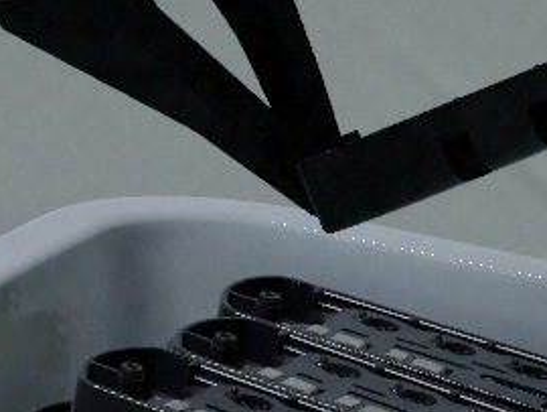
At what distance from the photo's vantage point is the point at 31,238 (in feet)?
3.171

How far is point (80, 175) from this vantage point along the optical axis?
4.031ft

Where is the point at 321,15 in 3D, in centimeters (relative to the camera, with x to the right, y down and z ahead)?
(1.2, -4.7, 119.6)

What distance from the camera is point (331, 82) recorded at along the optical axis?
3.933ft

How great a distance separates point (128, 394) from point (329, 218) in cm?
10.2

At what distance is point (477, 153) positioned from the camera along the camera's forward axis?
0.811 metres

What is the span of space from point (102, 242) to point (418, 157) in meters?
0.179

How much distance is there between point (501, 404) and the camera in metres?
0.950

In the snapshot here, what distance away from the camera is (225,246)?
1.005 m

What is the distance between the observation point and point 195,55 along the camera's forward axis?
0.816 metres

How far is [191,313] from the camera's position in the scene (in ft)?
3.301

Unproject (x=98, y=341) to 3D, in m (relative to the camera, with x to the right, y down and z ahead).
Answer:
(-0.035, 0.027, 0.988)

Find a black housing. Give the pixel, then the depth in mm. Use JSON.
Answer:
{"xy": [327, 372], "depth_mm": 945}
